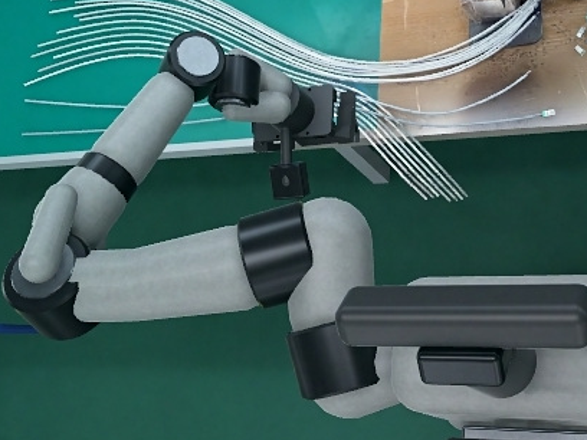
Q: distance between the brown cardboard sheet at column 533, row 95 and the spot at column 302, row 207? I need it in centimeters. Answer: 60.8 cm.
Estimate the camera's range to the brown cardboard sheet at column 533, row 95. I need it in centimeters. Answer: 133.0 cm.
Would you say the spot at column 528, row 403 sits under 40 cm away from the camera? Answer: Nope.
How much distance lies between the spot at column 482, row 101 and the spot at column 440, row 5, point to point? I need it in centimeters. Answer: 18.2 cm.
